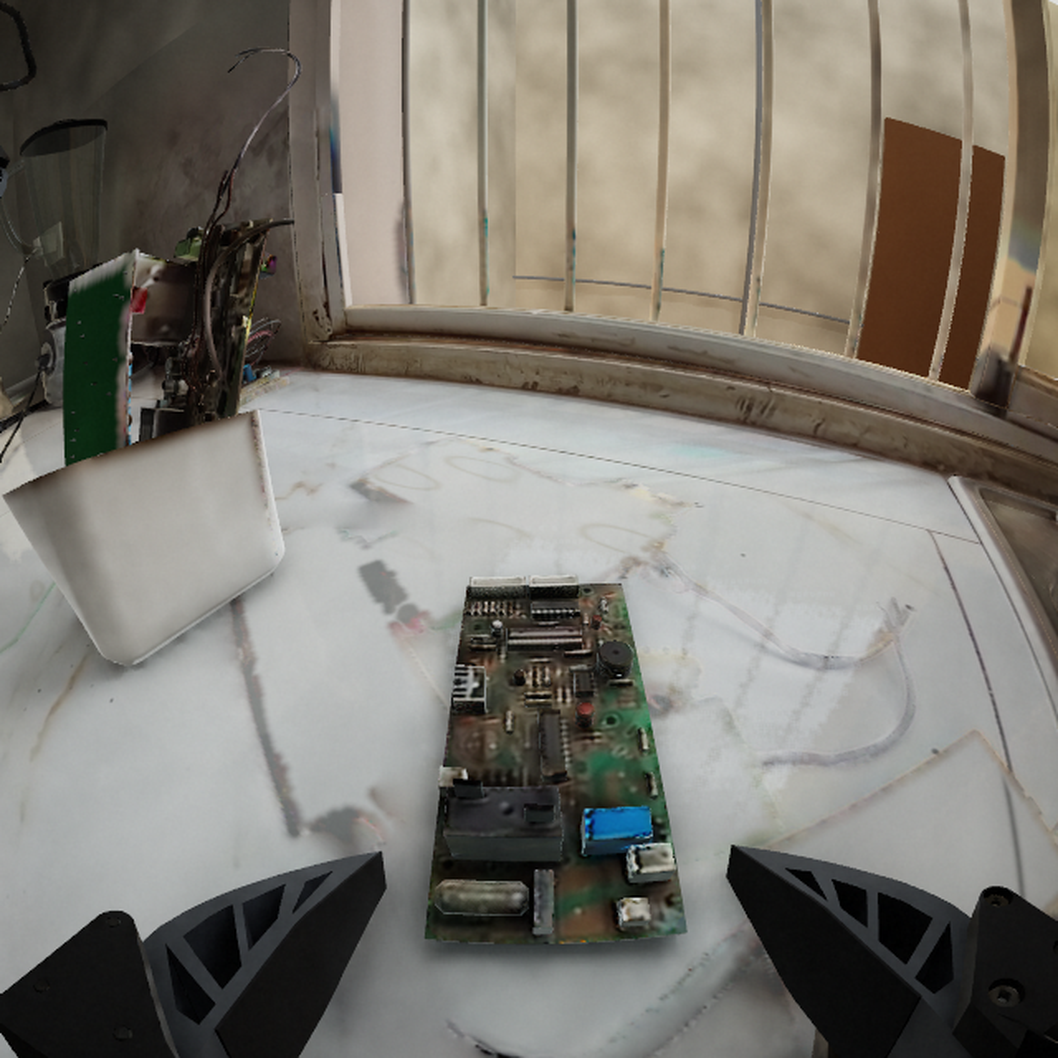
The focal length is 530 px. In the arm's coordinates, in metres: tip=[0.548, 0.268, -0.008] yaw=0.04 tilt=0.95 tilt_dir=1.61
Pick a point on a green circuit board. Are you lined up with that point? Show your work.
Green circuit board: at (90, 359)
Going straight down, the gripper lands at: (556, 905)
Error right in the picture ≈ -0.200 m
Error up in the picture ≈ 0.140 m
Picture right, in the arm's axes = (cos(yaw), sin(yaw)) = (cos(0.04), sin(0.04)) = (0.999, 0.040)
Picture up, in the arm's axes = (-sin(yaw), cos(yaw)) = (-0.040, 0.999)
Move = error right × picture right + error up × picture up = -0.200 × (0.999, 0.040) + 0.140 × (-0.040, 0.999) = (-0.205, 0.132) m
New position = tip + move = (0.548, 0.268) + (-0.205, 0.132) = (0.343, 0.400) m
Distance to move = √((-0.205)² + 0.132²) = 0.244 m
Lined up (within 0.02 m)? 0.244 ≥ 0.02, so no
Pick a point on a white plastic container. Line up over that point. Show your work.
White plastic container: at (172, 501)
Going straight down, the gripper lands at: (556, 905)
Error right in the picture ≈ -0.149 m
Error up in the picture ≈ 0.114 m
Picture right, in the arm's axes = (cos(yaw), sin(yaw)) = (cos(0.04), sin(0.04)) = (0.999, 0.040)
Picture up, in the arm's axes = (-sin(yaw), cos(yaw)) = (-0.040, 0.999)
Move = error right × picture right + error up × picture up = -0.149 × (0.999, 0.040) + 0.114 × (-0.040, 0.999) = (-0.153, 0.108) m
New position = tip + move = (0.548, 0.268) + (-0.153, 0.108) = (0.395, 0.376) m
Distance to move = √((-0.153)² + 0.108²) = 0.187 m
Lined up to begin with (within 0.02 m)? 0.187 ≥ 0.02, so no
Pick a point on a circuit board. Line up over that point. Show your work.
Circuit board: at (199, 347)
Going straight down, the gripper lands at: (556, 905)
Error right in the picture ≈ -0.158 m
Error up in the picture ≈ 0.172 m
Picture right, in the arm's axes = (cos(yaw), sin(yaw)) = (cos(0.04), sin(0.04)) = (0.999, 0.040)
Picture up, in the arm's axes = (-sin(yaw), cos(yaw)) = (-0.040, 0.999)
Move = error right × picture right + error up × picture up = -0.158 × (0.999, 0.040) + 0.172 × (-0.040, 0.999) = (-0.165, 0.166) m
New position = tip + move = (0.548, 0.268) + (-0.165, 0.166) = (0.383, 0.434) m
Distance to move = √((-0.165)² + 0.166²) = 0.234 m
Lined up to begin with (within 0.02 m)? 0.234 ≥ 0.02, so no
